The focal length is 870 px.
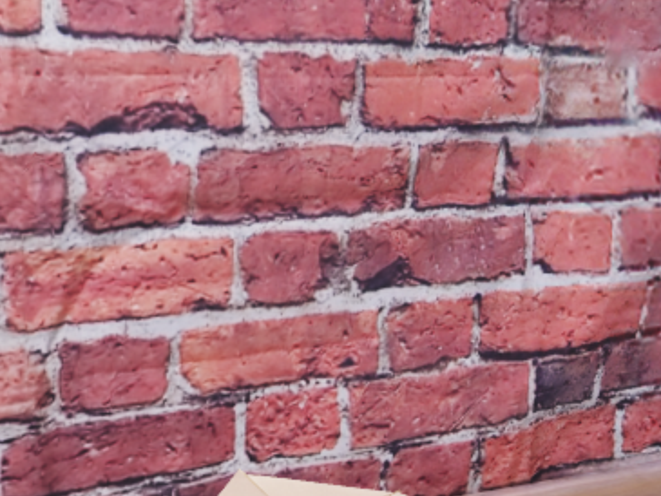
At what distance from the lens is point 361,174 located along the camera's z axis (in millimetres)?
727

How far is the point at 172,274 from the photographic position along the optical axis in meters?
0.67

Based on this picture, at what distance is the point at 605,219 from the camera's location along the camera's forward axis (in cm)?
85.5

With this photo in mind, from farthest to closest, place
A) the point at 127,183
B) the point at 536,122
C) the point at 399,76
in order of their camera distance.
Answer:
the point at 536,122 > the point at 399,76 > the point at 127,183

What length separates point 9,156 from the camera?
1.924 ft

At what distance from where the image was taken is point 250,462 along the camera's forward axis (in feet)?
2.42

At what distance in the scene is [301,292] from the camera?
727mm

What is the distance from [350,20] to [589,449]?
511 millimetres

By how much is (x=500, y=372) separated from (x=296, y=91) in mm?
339

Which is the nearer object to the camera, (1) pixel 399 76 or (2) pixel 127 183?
(2) pixel 127 183

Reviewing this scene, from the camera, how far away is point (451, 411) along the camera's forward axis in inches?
31.93

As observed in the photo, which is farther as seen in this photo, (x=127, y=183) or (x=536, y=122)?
(x=536, y=122)

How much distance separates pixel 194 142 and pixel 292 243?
4.76 inches

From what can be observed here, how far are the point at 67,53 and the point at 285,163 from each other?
0.609 feet

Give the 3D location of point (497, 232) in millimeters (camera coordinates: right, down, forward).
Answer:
(152, -14, 809)

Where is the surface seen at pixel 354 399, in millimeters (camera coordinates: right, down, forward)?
(20, 132, 766)

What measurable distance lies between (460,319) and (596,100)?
24.4 cm

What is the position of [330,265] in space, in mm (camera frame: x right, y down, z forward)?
(0, 14, 735)

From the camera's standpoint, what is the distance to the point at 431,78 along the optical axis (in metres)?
0.74

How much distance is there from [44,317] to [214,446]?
18.5cm

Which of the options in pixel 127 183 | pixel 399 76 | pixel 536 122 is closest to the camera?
pixel 127 183

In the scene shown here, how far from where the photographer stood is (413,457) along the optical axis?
800mm
